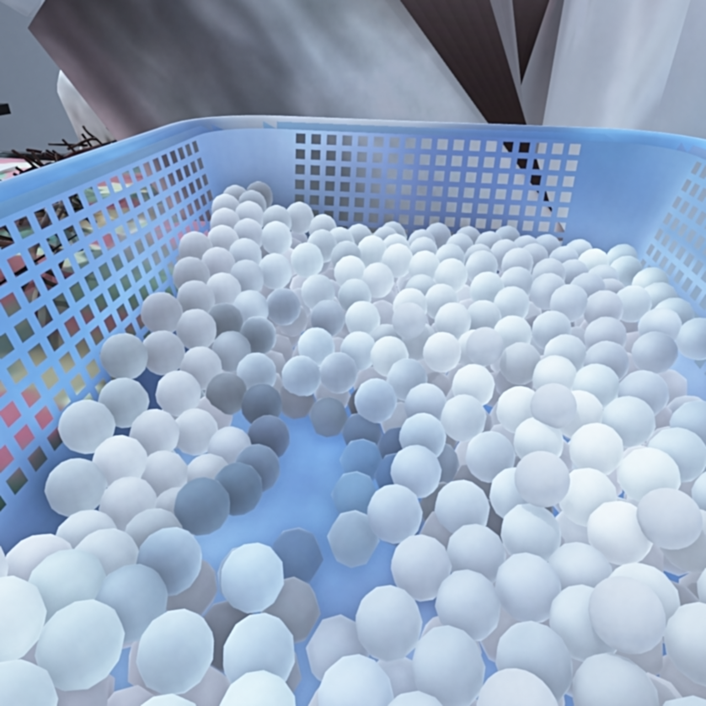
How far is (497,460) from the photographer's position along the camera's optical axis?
111 millimetres

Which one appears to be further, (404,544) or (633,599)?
(404,544)

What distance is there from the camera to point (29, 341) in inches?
4.25

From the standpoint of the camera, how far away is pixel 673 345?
0.439ft

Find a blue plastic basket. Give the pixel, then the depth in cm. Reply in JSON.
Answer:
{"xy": [636, 192], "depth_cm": 19.8}

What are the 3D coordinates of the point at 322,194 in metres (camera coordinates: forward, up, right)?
(0.216, 0.066, -0.013)

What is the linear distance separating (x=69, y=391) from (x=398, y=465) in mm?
76

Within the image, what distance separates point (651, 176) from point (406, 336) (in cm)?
12.2

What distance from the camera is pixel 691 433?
0.345 feet

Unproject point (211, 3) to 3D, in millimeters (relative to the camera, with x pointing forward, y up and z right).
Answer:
(232, 156, -63)

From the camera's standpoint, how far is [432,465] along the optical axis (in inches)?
4.28

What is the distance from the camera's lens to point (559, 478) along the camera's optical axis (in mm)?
92

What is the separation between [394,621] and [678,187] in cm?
17.8

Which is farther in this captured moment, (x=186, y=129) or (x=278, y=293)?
(x=186, y=129)

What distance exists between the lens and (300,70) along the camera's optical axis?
247mm

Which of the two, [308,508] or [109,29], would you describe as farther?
[109,29]

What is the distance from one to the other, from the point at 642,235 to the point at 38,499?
0.685 feet

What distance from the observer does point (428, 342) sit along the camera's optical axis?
0.475 feet
